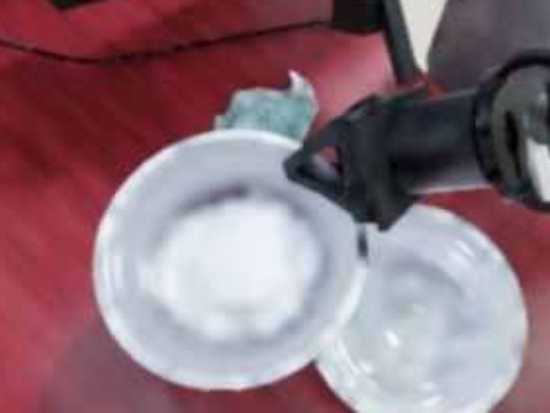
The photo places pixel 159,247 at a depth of 38.2 cm.
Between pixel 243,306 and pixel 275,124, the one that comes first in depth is pixel 243,306.
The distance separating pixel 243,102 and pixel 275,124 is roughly 5.7 cm.
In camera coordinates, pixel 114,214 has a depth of 34.8 cm.
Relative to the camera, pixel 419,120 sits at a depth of 26.8 cm.
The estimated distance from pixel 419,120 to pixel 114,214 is 20.7 cm.
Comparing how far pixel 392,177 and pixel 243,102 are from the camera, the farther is pixel 243,102.
